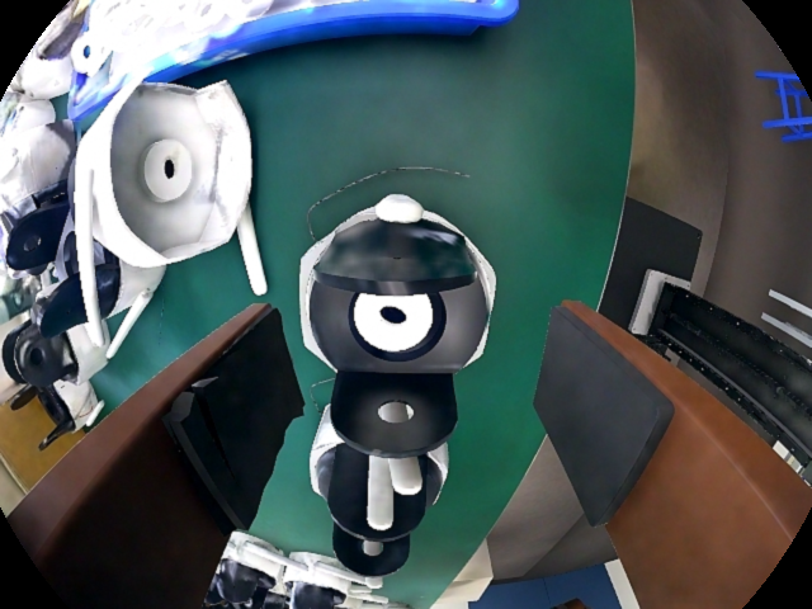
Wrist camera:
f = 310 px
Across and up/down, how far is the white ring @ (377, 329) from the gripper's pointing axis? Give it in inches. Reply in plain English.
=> The alignment correction needed for the white ring @ (377, 329) in the gripper's frame is 0.8 inches left and 1.5 inches down.
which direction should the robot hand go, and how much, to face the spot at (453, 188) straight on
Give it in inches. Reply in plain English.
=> I'd say 1.2 inches right and 1.5 inches up.
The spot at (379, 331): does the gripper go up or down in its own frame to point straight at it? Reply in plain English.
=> In the gripper's own frame, pointing straight at the spot at (379, 331) requires the gripper to move down.
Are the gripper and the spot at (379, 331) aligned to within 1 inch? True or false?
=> False.
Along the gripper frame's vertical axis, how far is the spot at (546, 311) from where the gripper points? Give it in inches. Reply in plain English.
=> The TCP, moving up or down in the gripper's own frame to center on the spot at (546, 311), needs to go 2.3 inches down.
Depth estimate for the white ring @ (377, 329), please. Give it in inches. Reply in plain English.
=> The camera is 6.8 inches from the white ring @ (377, 329).
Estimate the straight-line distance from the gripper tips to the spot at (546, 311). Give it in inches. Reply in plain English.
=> That's about 8.7 inches.
